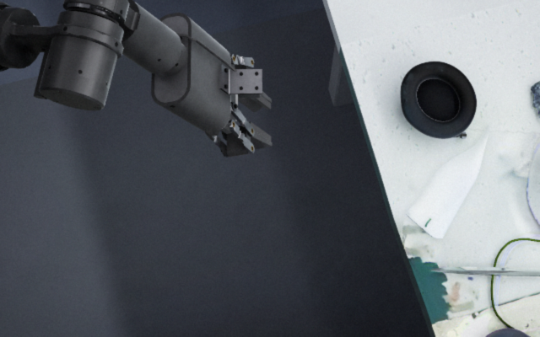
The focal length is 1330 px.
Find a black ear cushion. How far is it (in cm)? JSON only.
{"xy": [445, 115], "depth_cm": 162.1}
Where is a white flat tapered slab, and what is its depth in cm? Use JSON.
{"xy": [433, 206], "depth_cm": 161.2}
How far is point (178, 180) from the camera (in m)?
2.401
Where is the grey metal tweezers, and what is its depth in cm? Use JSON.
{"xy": [468, 270], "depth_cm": 158.3}
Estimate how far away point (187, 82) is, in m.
1.302
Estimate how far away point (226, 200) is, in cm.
239.0
